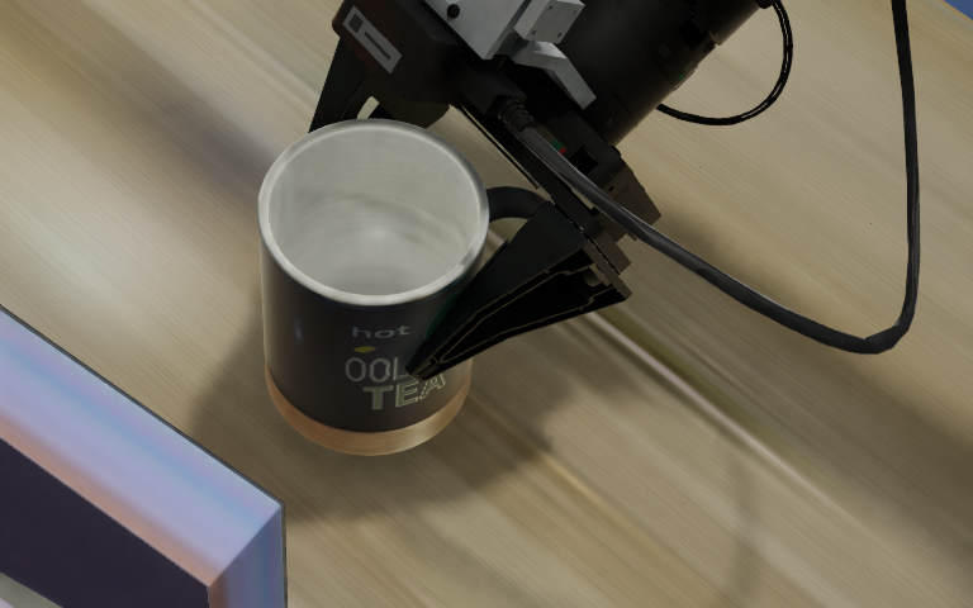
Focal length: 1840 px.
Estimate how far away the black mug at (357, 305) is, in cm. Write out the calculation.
Physical size ≈ 12.5 cm
Edges: (304, 436), (429, 131)
Size in the image = √((429 - 304)² + (436 - 131)²) = 330 px
Depth = focal length · physical size / size in the image = 1840 · 12.5 / 330 = 69.7 cm
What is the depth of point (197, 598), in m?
0.479
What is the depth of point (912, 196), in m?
0.595
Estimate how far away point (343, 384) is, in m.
0.645
